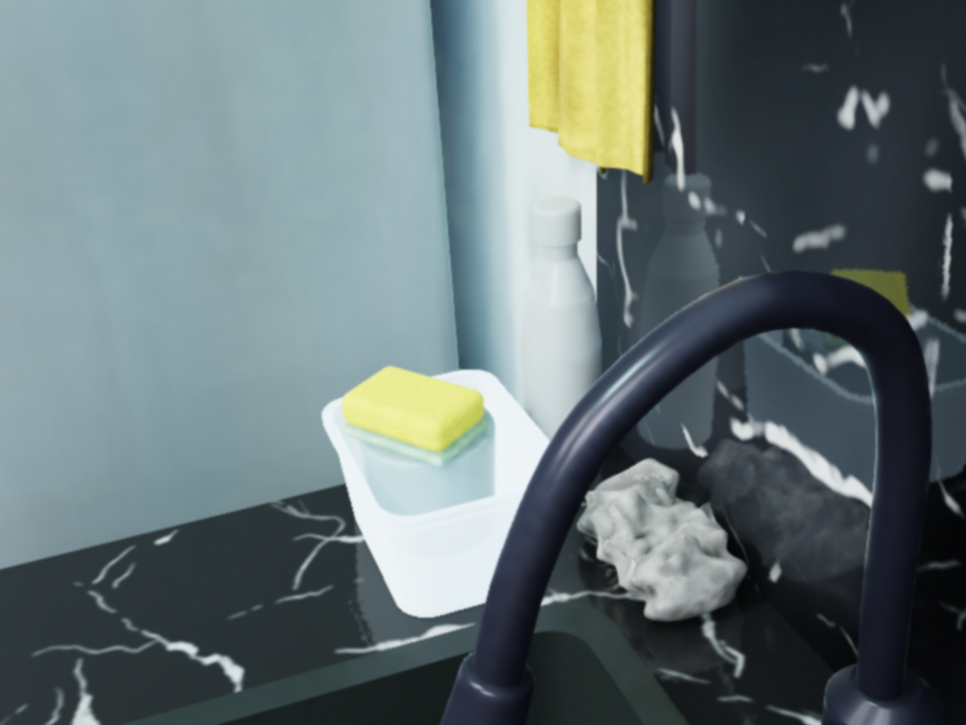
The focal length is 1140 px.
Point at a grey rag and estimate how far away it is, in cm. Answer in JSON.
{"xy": [642, 512], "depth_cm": 64.8}
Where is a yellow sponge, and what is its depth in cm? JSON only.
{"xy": [442, 415], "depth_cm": 64.1}
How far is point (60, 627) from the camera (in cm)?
67.0
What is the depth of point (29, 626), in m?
0.67
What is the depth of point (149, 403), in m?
0.88
